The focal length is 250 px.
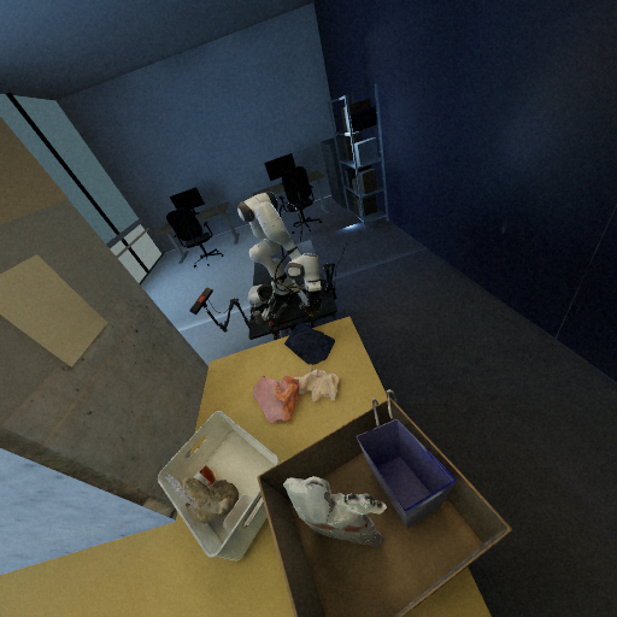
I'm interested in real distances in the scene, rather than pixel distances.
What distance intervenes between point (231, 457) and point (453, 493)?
80.8cm

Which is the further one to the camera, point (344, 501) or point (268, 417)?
point (268, 417)

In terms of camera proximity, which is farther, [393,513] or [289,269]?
[289,269]

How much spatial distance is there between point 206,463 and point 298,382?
19.71 inches

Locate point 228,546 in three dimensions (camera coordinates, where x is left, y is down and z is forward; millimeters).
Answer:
(229, 680, 719)

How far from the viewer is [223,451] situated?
107.6 centimetres

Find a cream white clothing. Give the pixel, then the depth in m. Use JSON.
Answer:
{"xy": [313, 382], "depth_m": 1.202}

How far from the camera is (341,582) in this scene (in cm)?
69.0

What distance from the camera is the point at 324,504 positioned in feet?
1.681

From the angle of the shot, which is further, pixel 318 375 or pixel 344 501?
pixel 318 375

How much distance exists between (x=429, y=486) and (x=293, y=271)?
3.275 ft

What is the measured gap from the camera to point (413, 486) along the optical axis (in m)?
0.804

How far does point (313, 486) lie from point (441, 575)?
50.1 cm

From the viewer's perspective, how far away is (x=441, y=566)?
66.2 cm

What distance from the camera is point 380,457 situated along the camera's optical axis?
841mm

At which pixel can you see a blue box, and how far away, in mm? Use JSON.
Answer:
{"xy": [418, 498], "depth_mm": 778}

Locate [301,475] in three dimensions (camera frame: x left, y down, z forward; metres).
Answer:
(0.021, 0.539, 0.812)

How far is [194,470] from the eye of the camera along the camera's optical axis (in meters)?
1.022

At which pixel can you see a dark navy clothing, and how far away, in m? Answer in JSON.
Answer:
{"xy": [303, 339], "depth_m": 1.452}

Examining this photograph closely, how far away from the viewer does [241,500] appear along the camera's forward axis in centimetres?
83.9
